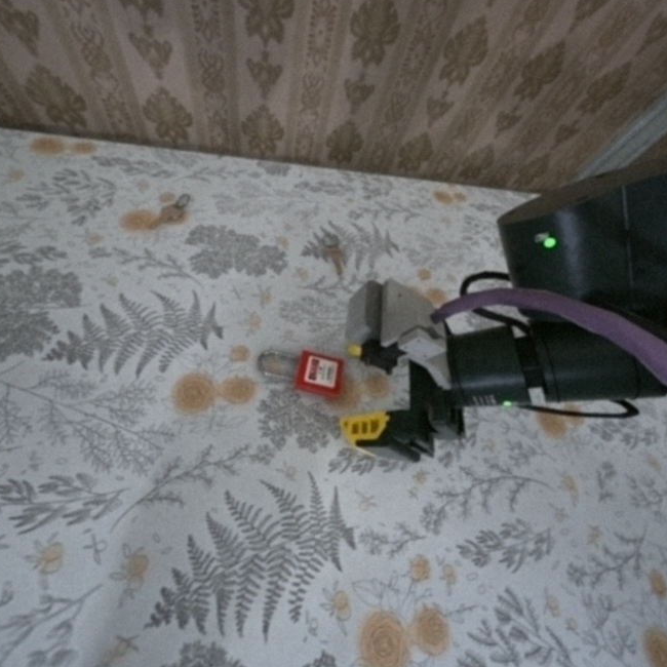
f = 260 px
* **depth offset the spot at pixel [377, 380] relative to the spot at pixel [81, 504]:** 12 cm
* **camera proximity the red padlock @ [327, 375] vs the spot at pixel [375, 287]:** the spot at pixel [375, 287]
* **the spot at pixel [422, 314] depth (from camera):** 14 cm
* **the spot at pixel [272, 470] camera depth:** 23 cm
* **closest between the spot at pixel [506, 289] and the spot at pixel [66, 57]:** the spot at pixel [506, 289]
* **the spot at pixel [81, 504] distance from the red padlock @ [327, 375]:** 22 cm
